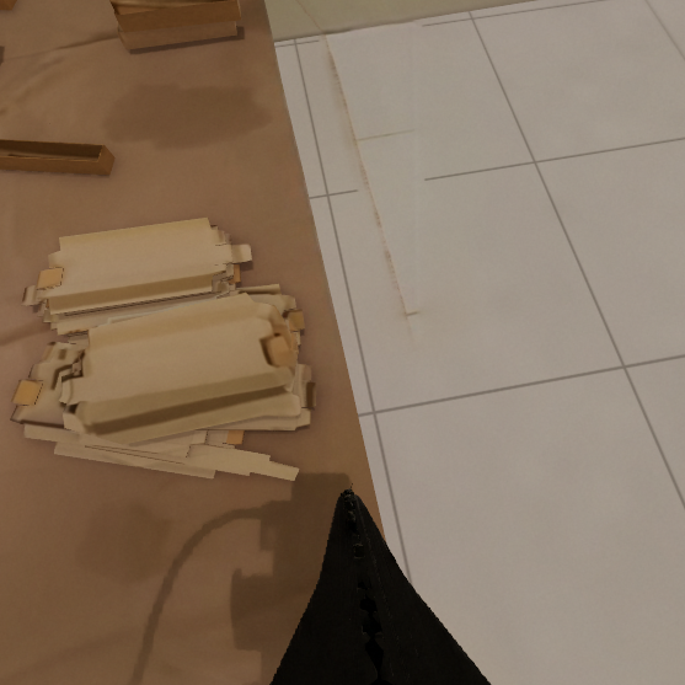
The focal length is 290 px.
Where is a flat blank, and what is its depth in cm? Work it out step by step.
Position in the image: (139, 461)
Opposite edges: (55, 447), (215, 472)
Size in the image = √((215 - 55)² + (472 - 447)²) = 162 px
True size ≈ 13.3 cm
Distance from the camera = focal length × true size / size in the image = 290 × 13.3 / 162 = 23.8 cm
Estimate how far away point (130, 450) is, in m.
0.227
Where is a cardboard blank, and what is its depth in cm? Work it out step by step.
Position in the image: (230, 379)
Opposite edges: (61, 388), (292, 350)
Size in the image = √((292 - 61)² + (388 - 350)²) = 234 px
True size ≈ 18.3 cm
Distance from the camera = focal length × true size / size in the image = 290 × 18.3 / 234 = 22.7 cm
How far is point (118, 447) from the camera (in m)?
0.222
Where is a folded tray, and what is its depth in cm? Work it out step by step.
Position in the image: (180, 20)
Opposite edges: (119, 22), (240, 9)
Size in the image = √((240 - 119)² + (22 - 9)²) = 122 px
True size ≈ 13.5 cm
Distance from the camera = focal length × true size / size in the image = 290 × 13.5 / 122 = 32.1 cm
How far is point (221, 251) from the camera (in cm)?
25.8
